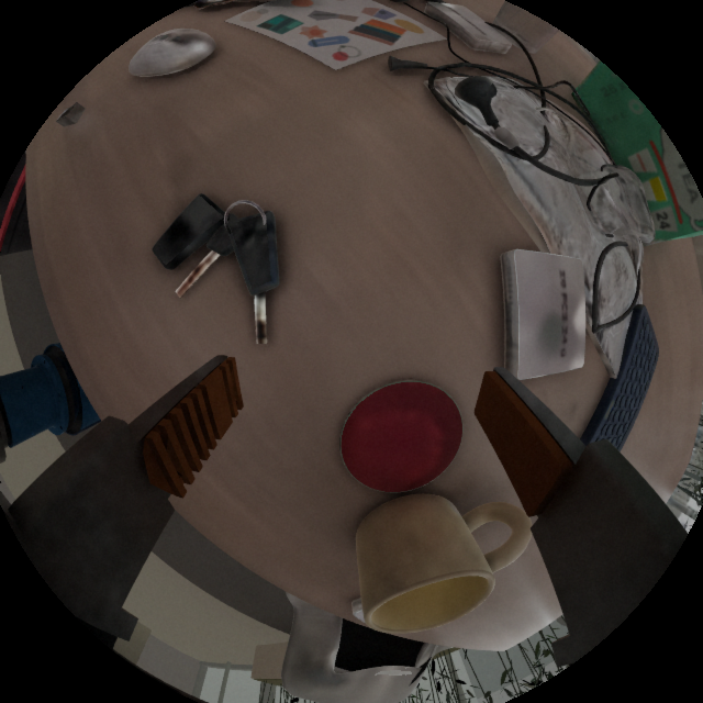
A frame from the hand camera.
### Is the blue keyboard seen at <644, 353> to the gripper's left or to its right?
right

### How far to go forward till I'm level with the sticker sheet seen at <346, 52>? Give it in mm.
154

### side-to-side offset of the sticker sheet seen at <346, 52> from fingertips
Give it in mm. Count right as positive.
-15

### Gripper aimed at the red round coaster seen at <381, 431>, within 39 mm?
nope

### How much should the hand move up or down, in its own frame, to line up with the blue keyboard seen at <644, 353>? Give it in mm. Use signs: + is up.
-32

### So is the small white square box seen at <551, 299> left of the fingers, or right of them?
right

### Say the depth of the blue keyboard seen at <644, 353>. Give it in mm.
176

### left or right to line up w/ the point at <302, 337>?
left

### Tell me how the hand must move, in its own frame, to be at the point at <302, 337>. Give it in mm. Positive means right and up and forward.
[-38, -17, 93]

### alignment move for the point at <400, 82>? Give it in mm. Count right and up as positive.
[31, 194]

